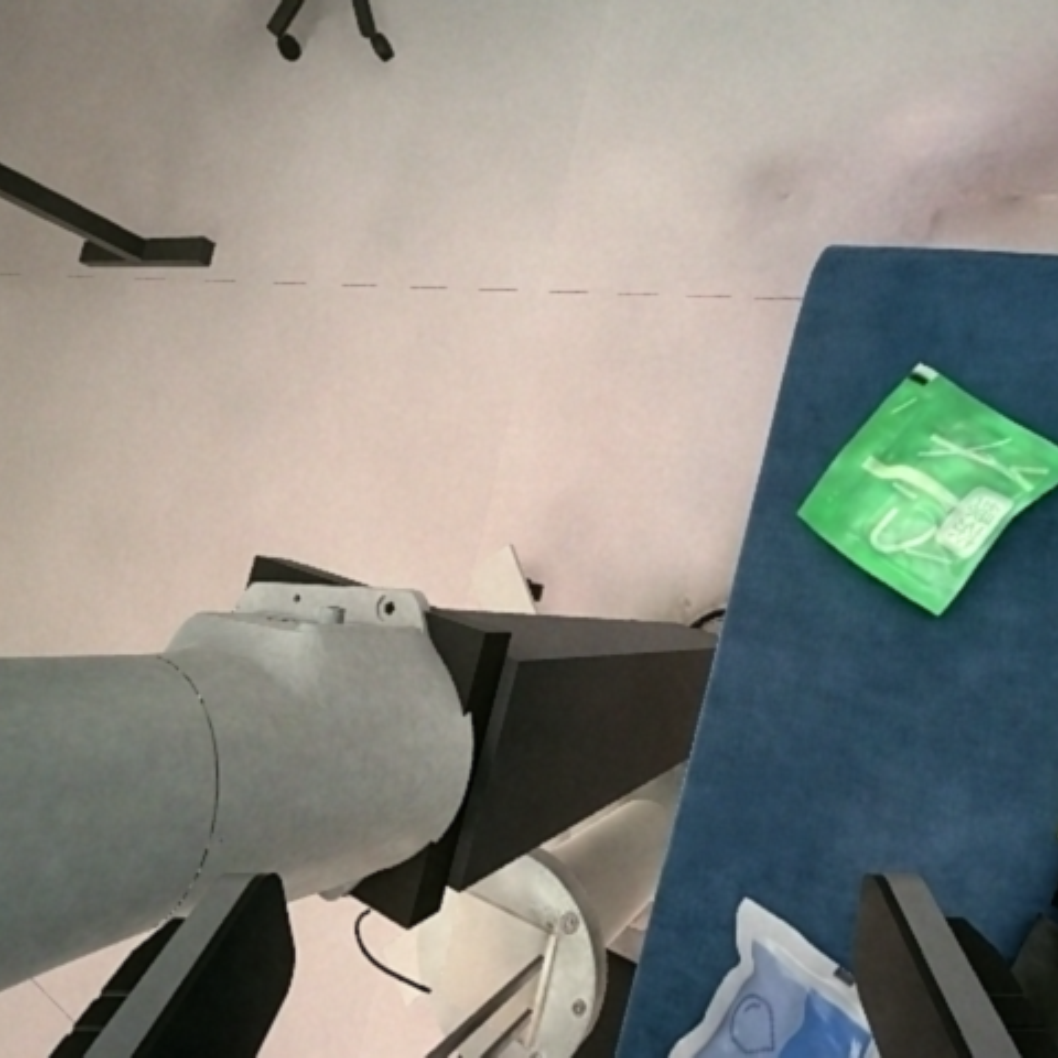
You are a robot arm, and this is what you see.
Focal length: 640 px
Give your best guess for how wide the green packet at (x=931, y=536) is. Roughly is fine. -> 10 centimeters
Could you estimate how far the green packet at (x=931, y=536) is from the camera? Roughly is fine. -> 30 centimeters
